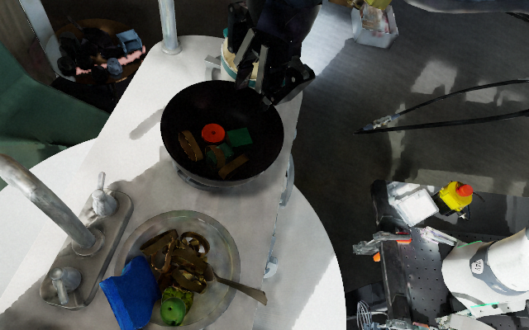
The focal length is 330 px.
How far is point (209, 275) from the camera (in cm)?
48.5
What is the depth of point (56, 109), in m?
1.374
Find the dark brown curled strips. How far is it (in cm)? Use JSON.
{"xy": [192, 261], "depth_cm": 47.6}
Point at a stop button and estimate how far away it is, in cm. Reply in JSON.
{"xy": [458, 194], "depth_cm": 94.2}
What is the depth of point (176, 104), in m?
0.485
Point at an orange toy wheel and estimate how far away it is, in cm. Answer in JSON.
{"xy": [210, 130], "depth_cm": 52.3}
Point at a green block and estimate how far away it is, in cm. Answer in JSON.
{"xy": [239, 143], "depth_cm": 50.4}
